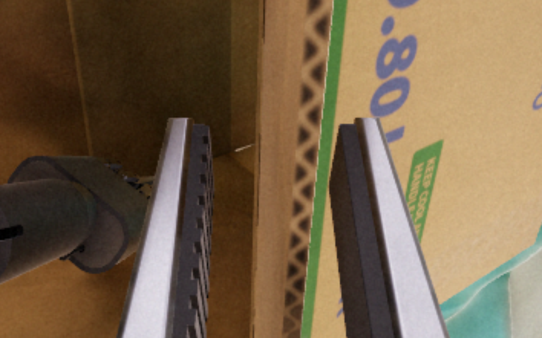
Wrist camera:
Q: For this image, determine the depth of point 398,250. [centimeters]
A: 8.4 cm
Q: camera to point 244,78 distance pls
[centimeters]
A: 59.8 cm
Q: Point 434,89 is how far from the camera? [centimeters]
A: 30.4 cm
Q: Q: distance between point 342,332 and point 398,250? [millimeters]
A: 316 mm
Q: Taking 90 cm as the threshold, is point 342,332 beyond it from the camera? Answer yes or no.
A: no
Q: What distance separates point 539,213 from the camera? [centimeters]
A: 49.9 cm
